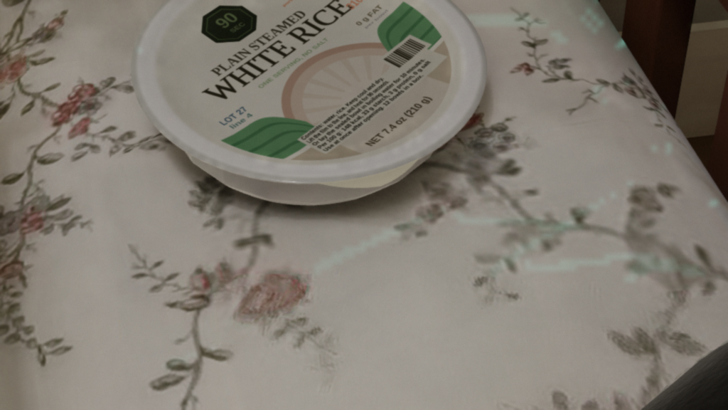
What is the Euclidean distance between the spot at pixel column 329, row 197 and the spot at pixel column 332, row 132, in inches? No need to be exact.
1 in
Need the farther of the spot at pixel column 638, row 36 and the spot at pixel column 313, row 328 from the camera.
The spot at pixel column 638, row 36
How far does the spot at pixel column 611, row 3 lie from the point of view of this shot, in inches? No need to be exact.
62 in
I need to know: is the spot at pixel column 332, row 132 over 14 in from the camera? (yes/no)
Yes
distance camera the spot at pixel column 507, row 192
Use inches. No need to be exact.
21 in
What is the distance between the spot at pixel column 313, row 328 and the spot at pixel column 638, row 36, measured point to point, in inches? No need to be exact.
11 in
